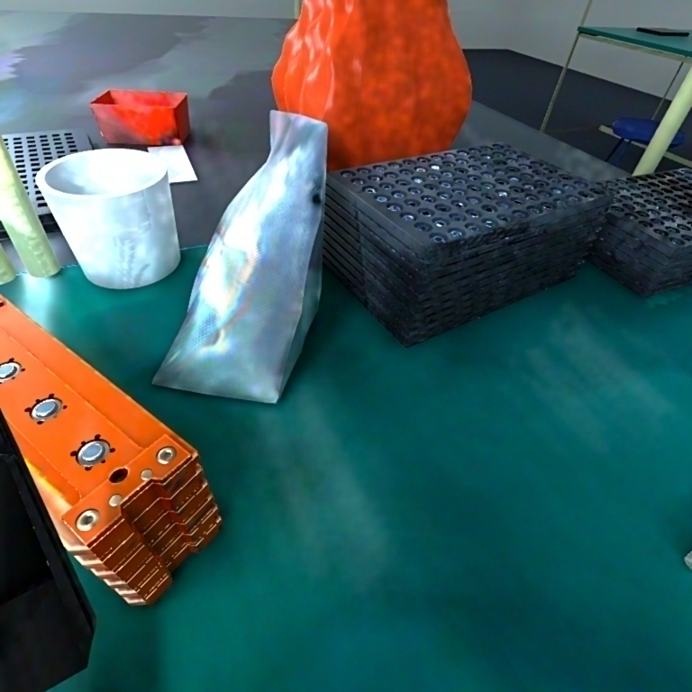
Operator: Which sits closer to the camera, the silvery bag seen at (255, 255) or the small red bin seen at (133, 118), in this frame? Reply in plain English.
Robot: It's the silvery bag.
Operator: What's the depth to pixel (101, 448) (centimeters)? Reply in plain English.
Robot: It's roughly 19.4 cm from the lens.
Operator: What's the distance to pixel (394, 194) from the camera position (centimeters)? Reply in plain English.
Robot: Around 39.9 cm.
Operator: Looking at this photo, what's the depth of the white cylinder seen at (120, 252) (centimeters)? Reply in plain English.
Robot: Approximately 39.3 cm.
Operator: Guess how far pixel (308, 175) is from the lens. In centimeters, please. Reply in plain English.
Robot: 35.5 cm.
Operator: How far do you reckon the white cylinder seen at (120, 252) is from pixel (308, 175) (centimeters)? Reply in plain English.
Robot: approx 19.3 cm
Operator: Please report the distance between the lens and pixel (26, 600). In centimeters, please. Reply in plain English.
Robot: Maybe 7.9 cm.
Operator: From where this photo was taken, how far away is pixel (570, 323) (centimeters)? Reply in plain English.
Robot: That's 43.6 cm.
